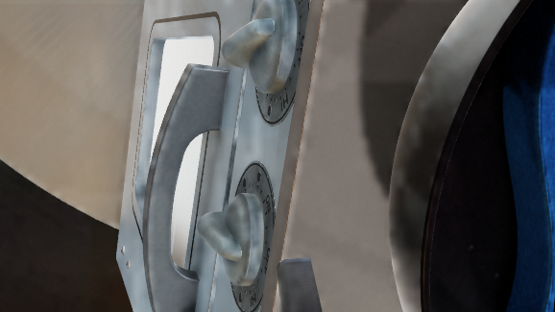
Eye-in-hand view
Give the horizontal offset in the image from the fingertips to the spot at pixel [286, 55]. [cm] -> Maybe 2.1 cm left.
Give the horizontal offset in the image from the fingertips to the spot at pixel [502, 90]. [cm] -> Maybe 3.8 cm right.
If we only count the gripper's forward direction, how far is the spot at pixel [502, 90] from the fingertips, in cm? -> Roughly 8.4 cm.
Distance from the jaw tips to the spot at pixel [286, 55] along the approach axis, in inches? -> That'd be 5.2 in.
